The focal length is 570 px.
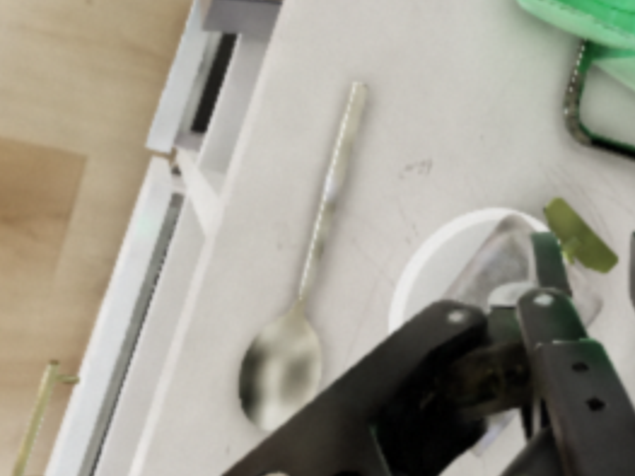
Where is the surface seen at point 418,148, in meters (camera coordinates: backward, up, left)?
(-0.288, 0.046, -0.054)

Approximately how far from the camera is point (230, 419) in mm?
294

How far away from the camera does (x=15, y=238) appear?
0.844 meters

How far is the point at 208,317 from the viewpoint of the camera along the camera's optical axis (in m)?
0.282

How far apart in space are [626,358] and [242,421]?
0.241 m

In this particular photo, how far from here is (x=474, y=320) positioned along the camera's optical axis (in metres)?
0.110

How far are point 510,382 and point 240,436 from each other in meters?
0.203

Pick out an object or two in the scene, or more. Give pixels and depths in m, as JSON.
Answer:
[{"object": "metal spoon", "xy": [281, 363], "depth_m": 0.291}]

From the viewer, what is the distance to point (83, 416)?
20.30 inches

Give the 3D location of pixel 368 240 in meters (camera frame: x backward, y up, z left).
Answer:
(-0.292, -0.001, -0.029)

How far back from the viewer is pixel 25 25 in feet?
2.606

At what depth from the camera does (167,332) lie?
0.493 metres

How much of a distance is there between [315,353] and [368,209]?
0.240 ft

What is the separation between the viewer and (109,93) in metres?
0.828
